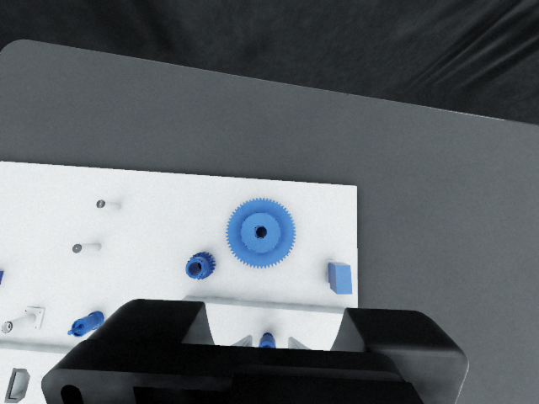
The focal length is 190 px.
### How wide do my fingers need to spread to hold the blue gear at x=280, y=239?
6.1 cm

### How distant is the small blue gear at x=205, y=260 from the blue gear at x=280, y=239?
6.7 cm

